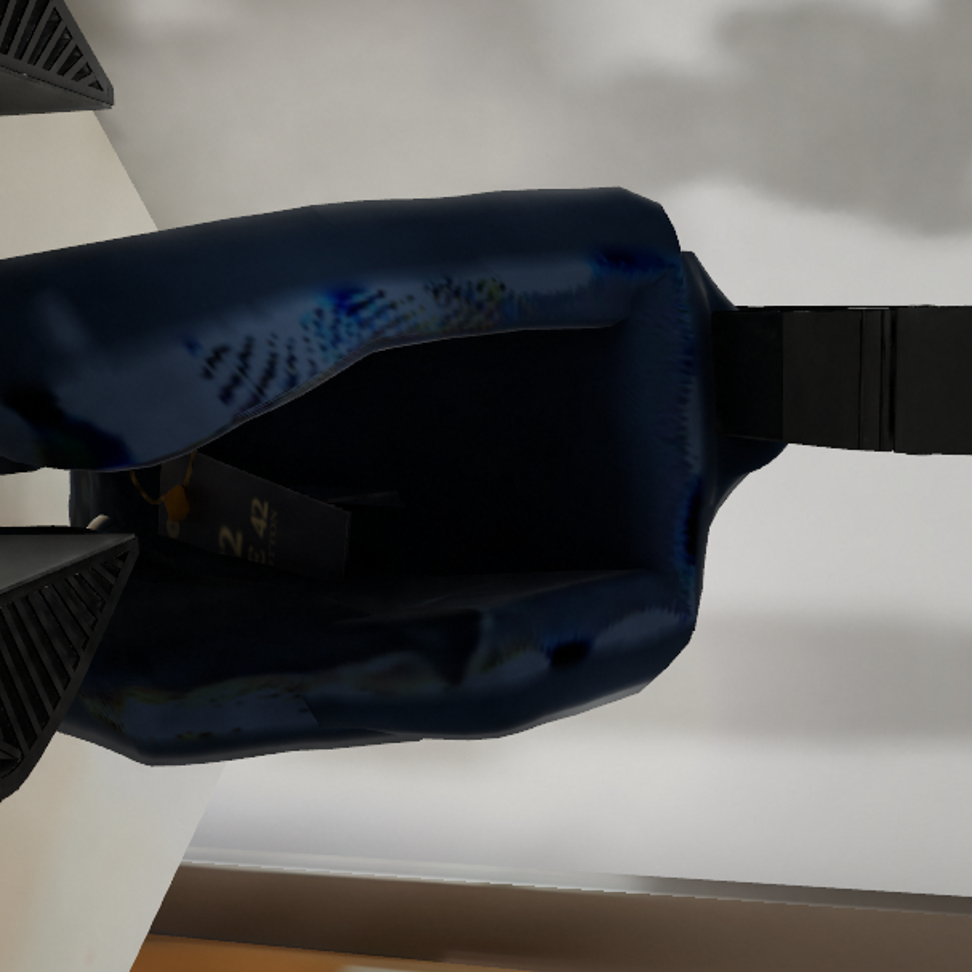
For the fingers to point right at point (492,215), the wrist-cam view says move up.
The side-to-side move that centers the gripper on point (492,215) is 5.9 centimeters right.
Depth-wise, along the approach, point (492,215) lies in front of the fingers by 4.9 centimeters.
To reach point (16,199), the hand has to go left.
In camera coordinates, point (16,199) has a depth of 48.2 centimeters.
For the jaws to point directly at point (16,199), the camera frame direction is up.
